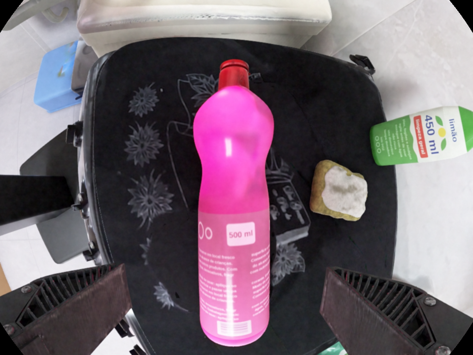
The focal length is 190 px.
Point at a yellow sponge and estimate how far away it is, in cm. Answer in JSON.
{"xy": [331, 199], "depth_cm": 20.1}
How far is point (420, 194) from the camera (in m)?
0.28
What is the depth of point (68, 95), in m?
0.71
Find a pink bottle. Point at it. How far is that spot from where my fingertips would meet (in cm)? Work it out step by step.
Where the fingertips would meet: at (235, 278), depth ≈ 9.2 cm
Pink bottle: at (233, 290), depth ≈ 12.8 cm
Ahead = object depth - fingertip depth = 12.8 - 9.2 = 3.6 cm
Right of the fingertips ≈ -0.2 cm
Down from the fingertips ≈ 3.2 cm
Total distance = sqrt(ahead^2 + right^2 + down^2) = sqrt(3.6^2 + (-0.2)^2 + 3.2^2) = 4.8 cm
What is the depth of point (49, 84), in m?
0.62
